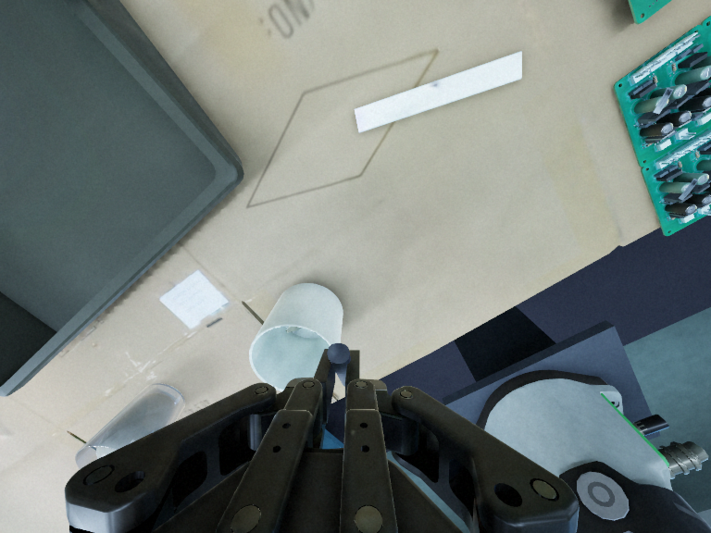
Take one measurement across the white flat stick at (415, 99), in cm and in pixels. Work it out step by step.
Actual size ≈ 14.9 cm
Endpoints: (356, 119), (522, 64)
Size in pixels = √((522 − 356)² + (119 − 64)²) = 175 px
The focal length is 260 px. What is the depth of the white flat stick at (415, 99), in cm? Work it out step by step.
Distance from the camera = focal length × actual size ÷ size in pixels = 260 × 14.9 ÷ 175 = 22.1 cm
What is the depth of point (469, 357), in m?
0.456
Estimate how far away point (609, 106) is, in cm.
23.8
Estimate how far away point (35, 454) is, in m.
0.434
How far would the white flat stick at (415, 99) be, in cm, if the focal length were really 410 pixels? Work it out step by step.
Distance from the camera = focal length × actual size ÷ size in pixels = 410 × 14.9 ÷ 175 = 34.9 cm
